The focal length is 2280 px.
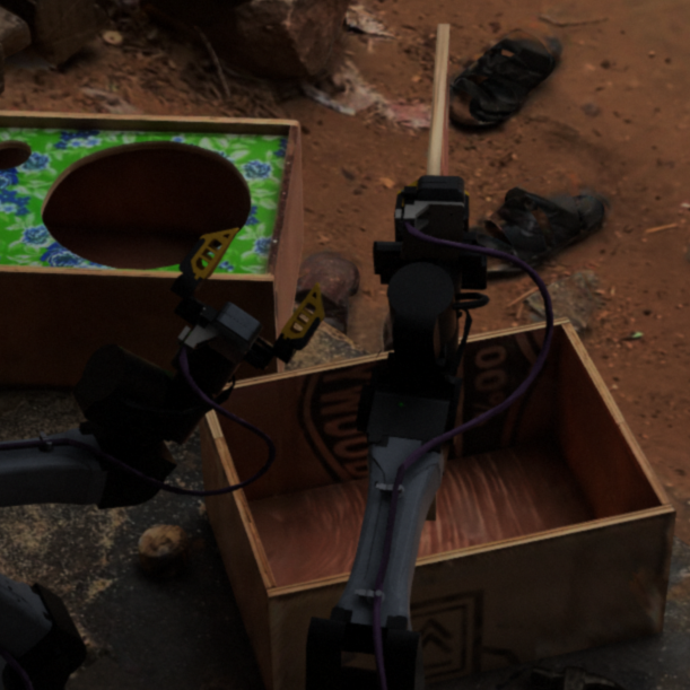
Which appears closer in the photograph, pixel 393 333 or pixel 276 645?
pixel 393 333

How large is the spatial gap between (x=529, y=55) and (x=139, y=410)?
1.778m

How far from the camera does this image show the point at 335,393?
99.88 inches

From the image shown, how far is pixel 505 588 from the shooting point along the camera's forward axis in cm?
234.9

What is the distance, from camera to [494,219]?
11.254ft

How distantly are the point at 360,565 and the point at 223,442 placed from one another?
1.869 ft

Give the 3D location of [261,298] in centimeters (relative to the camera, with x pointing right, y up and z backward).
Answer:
(-9.7, 5.4, -263.7)

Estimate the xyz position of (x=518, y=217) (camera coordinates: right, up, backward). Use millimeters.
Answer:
(262, 192, -3421)

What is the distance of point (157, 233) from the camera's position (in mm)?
2980

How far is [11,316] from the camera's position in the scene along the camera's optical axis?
2692 mm

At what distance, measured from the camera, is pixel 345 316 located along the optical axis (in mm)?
3168

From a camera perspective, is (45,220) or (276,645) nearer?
(276,645)

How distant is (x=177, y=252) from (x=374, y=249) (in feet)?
3.105

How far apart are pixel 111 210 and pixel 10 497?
2.910ft

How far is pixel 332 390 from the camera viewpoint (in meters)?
2.532

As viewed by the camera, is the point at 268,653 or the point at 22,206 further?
the point at 22,206

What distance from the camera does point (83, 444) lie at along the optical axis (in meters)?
2.152
